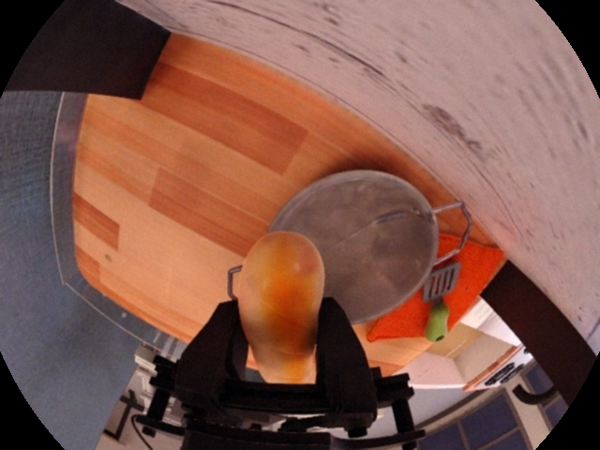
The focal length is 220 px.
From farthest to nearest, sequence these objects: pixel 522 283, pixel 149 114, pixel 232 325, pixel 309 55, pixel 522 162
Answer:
pixel 522 283, pixel 149 114, pixel 232 325, pixel 309 55, pixel 522 162

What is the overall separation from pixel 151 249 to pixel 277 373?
126mm

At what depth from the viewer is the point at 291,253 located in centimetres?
7.0

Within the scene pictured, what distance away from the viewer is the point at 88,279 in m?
0.161

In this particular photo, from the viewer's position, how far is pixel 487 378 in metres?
0.295

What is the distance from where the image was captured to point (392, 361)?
20.8cm

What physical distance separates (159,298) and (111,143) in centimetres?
13.3

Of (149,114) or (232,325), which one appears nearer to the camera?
(232,325)

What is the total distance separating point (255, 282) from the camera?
7.1 cm

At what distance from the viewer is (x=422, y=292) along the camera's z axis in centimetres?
15.0

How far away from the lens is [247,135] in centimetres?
11.2

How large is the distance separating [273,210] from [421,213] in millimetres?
83

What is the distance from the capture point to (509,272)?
0.145 meters

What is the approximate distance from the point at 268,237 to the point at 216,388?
5.6 centimetres

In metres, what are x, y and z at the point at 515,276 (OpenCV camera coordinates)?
(0.202, 0.048, 0.137)

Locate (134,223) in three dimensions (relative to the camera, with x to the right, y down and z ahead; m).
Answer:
(-0.121, -0.001, 0.133)

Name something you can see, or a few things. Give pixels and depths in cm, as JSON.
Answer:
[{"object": "spatula", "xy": [431, 334], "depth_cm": 15.6}, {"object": "metal wok pan", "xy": [357, 217], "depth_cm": 13.2}, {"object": "toy bread roll", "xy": [289, 277], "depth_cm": 6.9}]
